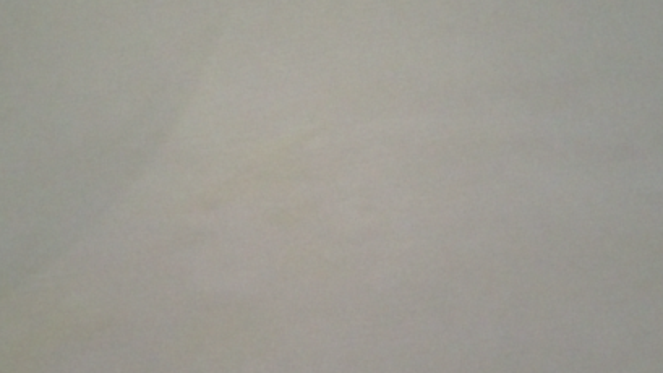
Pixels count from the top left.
**Question:** Let me check the distance from the spot at pixel <373, 214> to the spot at pixel <537, 167>. (Unit: cm) Roughly is fine.
**Answer:** around 5 cm

**Question:** What's the straight distance from the spot at pixel <51, 292> over to the spot at pixel <347, 54>, in cm? Roughly is fine.
**Answer:** around 12 cm

**Question:** Quick one: depth of the spot at pixel <209, 195>, in cm? Roughly is fine.
**Answer:** around 34 cm

